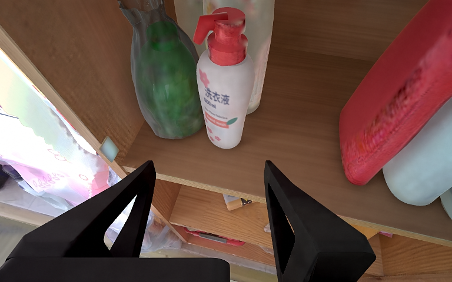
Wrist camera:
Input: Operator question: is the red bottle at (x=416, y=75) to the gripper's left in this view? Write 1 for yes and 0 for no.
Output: 0
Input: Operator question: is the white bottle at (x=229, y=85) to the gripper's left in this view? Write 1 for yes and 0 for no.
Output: 0
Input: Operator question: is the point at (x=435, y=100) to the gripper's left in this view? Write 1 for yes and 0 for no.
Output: 0
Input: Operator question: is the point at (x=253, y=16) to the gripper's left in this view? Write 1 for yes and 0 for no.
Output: 0
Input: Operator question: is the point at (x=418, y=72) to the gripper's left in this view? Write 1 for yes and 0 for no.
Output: 0
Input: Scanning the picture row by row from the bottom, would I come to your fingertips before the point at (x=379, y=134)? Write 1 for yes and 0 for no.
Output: 1
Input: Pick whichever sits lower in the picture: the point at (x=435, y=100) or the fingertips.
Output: the fingertips
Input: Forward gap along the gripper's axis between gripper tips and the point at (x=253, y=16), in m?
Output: 0.122
